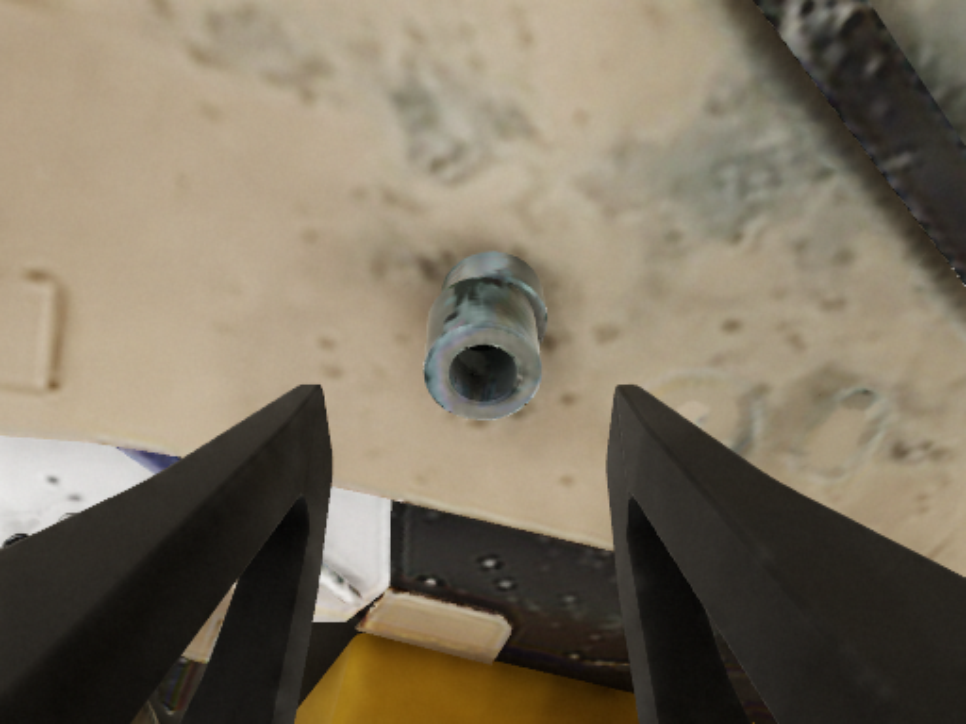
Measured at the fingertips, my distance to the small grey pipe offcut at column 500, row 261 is 46mm.
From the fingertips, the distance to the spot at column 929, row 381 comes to 110mm.
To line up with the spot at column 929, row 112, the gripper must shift right.
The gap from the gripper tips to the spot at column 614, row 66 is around 65mm.
